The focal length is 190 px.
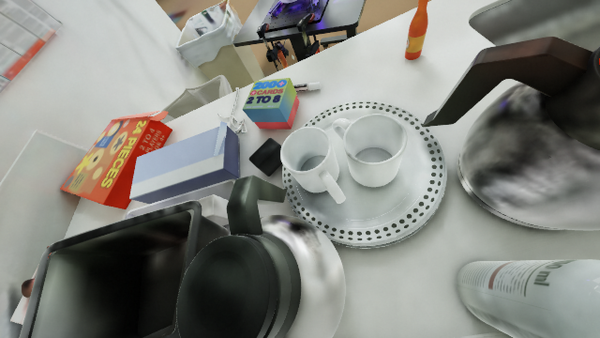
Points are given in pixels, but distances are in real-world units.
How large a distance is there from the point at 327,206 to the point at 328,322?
0.536 ft

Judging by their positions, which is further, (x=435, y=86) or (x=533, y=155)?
(x=435, y=86)

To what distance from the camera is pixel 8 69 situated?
563 mm

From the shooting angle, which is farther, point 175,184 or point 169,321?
point 175,184

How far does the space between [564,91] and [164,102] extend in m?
1.416

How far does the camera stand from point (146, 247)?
11.39 inches

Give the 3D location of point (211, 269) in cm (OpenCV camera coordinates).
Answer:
(-7.6, 8.6, 16.2)

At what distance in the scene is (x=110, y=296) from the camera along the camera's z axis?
0.259 meters

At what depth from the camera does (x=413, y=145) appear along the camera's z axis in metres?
0.312

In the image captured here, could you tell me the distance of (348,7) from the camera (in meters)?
0.728

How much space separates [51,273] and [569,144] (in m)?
0.551

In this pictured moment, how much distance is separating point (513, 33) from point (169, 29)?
6.081 ft

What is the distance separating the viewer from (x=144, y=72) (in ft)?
3.389

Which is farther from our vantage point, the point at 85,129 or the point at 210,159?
the point at 85,129

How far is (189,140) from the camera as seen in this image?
447 millimetres

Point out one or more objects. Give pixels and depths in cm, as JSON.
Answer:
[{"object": "small red sauce bottle", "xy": [418, 24], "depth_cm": 35.1}, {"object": "white mug", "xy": [321, 166], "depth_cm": 25.0}, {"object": "red box", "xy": [114, 155], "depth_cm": 54.2}, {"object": "coffee carafe", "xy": [549, 168], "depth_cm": 16.5}]

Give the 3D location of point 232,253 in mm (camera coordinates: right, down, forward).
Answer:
(-58, 72, 161)

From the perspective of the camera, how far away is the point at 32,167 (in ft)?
1.761
